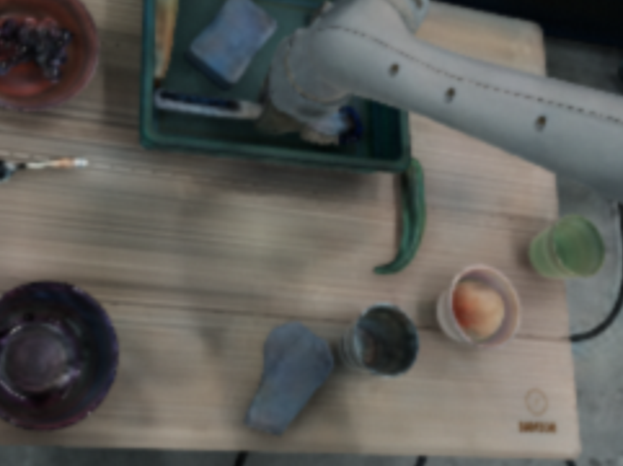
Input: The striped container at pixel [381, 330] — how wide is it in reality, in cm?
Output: 8.4 cm
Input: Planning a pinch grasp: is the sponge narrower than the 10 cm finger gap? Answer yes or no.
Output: yes
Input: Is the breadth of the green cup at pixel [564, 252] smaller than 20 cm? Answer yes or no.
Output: yes
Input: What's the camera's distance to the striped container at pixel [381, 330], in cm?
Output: 115.2 cm
